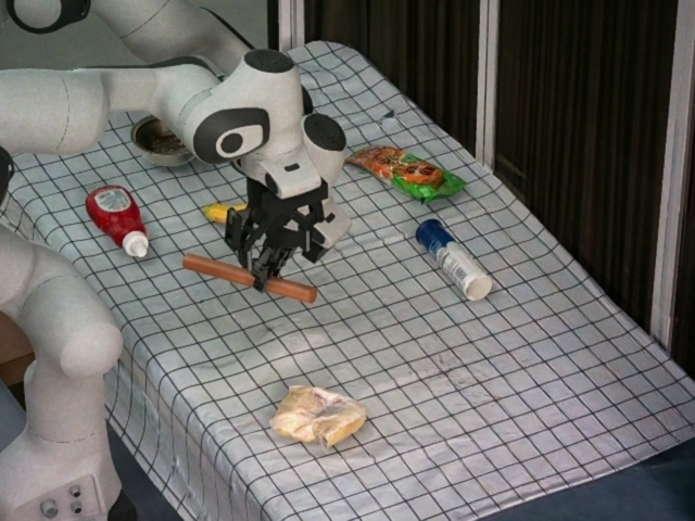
- The red bottle at (113, 206) to the reddish-brown rod at (235, 277), how far? A rough figure will do.
- About 0.3 meters, straight-line.
- So how far away from us is the reddish-brown rod at (235, 277) in this picture? A rough figure will do.
- Roughly 4.2 meters from the viewpoint.
- What's the depth of the red bottle at (113, 206) in this frame? A rough figure will do.
- The camera is 4.4 meters from the red bottle at (113, 206).
- Can you measure the spot at pixel (417, 375) to the spot at pixel (135, 211)? A rough figure will do.
- I'd say 0.6 meters.
- how far between the spot at pixel (234, 367) and the spot at pixel (450, 408)
A rough figure will do.
- That's roughly 0.3 meters.
- What's the distance from my viewpoint to the spot at pixel (417, 375)? A rough figure will do.
- The camera is 4.1 meters from the spot at pixel (417, 375).
- What's the length of the vector from the spot at pixel (262, 498) to the spot at pixel (350, 244)? A rough figure will do.
- I'd say 0.6 meters.
- The spot at pixel (350, 244) is how far from the camera? A rough figure will do.
- The depth is 4.4 meters.
